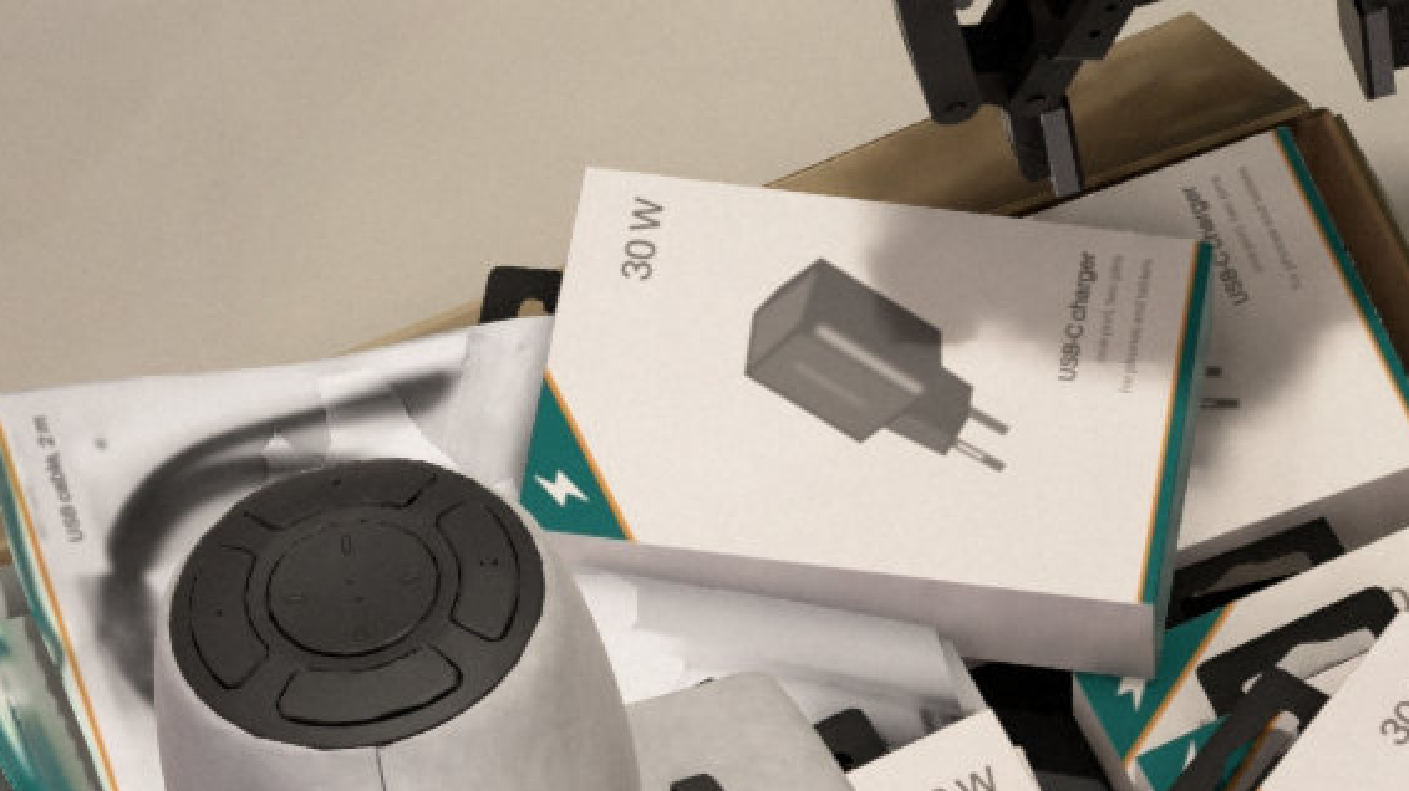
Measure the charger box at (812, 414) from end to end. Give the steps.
Real span ≈ 15.2 cm
Endpoints: (542, 381), (1192, 462)
Apparent span = √((1192 - 542)² + (462 - 381)²) = 655 px
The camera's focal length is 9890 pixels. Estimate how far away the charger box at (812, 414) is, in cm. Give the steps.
Depth = focal length · real span / apparent span = 9890 · 15.2 / 655 = 229.5 cm
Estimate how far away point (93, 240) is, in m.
2.573
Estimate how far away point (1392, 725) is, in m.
2.212
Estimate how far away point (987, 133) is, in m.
2.437
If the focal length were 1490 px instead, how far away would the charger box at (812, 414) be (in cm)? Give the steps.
Depth = focal length · real span / apparent span = 1490 · 15.2 / 655 = 34.6 cm
